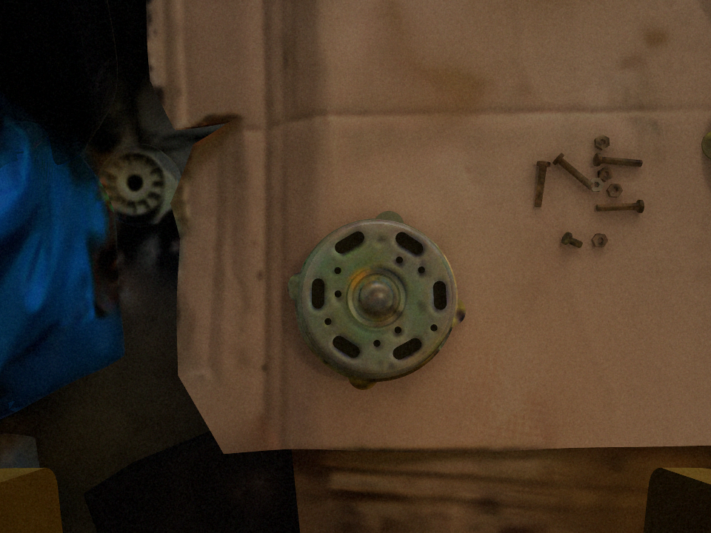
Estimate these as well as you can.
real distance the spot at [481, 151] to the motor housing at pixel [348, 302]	11.0 cm
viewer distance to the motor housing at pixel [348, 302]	30.9 cm
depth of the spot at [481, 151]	34.5 cm
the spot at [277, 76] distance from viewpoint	35.1 cm
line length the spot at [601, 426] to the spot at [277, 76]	24.7 cm
